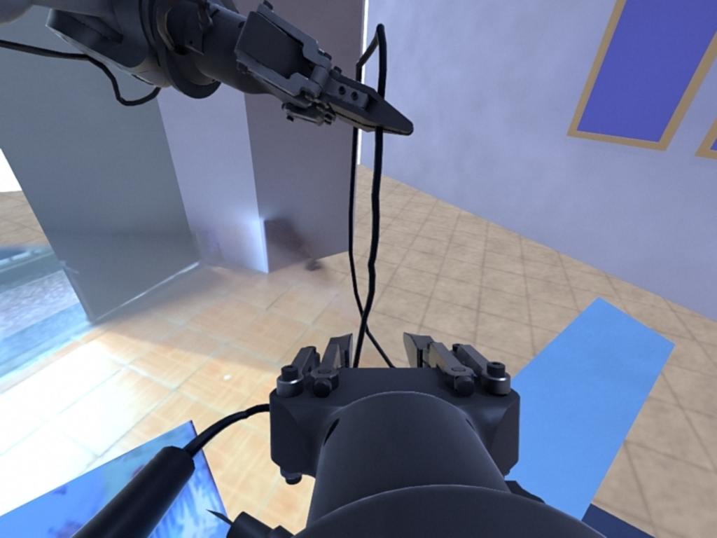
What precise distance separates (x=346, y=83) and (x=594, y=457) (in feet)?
1.113

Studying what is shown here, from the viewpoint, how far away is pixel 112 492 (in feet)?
0.622

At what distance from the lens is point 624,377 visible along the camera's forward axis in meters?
0.313

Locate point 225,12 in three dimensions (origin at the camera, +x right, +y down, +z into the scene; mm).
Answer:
(-96, -185, 222)

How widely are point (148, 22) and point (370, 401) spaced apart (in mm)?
308

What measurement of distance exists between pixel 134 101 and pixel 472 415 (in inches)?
15.47

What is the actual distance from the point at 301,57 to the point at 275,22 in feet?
0.077

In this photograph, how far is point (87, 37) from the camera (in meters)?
0.251

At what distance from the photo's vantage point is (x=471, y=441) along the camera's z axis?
2.86 inches

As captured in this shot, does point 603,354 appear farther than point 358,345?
Yes

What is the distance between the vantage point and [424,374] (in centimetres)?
13.2

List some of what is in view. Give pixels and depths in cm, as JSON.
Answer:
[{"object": "black cord", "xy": [377, 217], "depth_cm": 23.5}]

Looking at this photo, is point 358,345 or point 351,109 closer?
point 351,109

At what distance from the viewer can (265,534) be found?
0.065 m

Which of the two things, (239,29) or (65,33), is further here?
(65,33)

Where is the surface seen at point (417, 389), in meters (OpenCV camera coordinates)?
(0.023, 0.046, 0.117)

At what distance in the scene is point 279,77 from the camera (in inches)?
8.01

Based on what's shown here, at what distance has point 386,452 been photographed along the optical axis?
6.4cm
